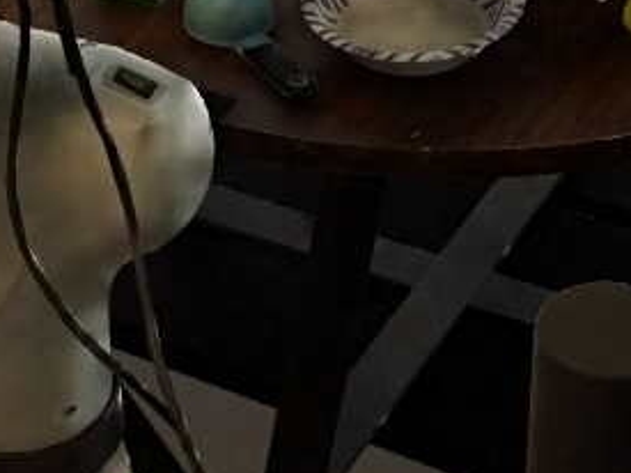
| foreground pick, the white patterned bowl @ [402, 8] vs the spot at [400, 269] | The white patterned bowl @ [402, 8]. |
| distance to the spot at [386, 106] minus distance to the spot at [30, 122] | 0.32 meters. |
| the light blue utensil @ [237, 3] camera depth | 1.49 meters. |
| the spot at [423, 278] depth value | 1.97 meters. |
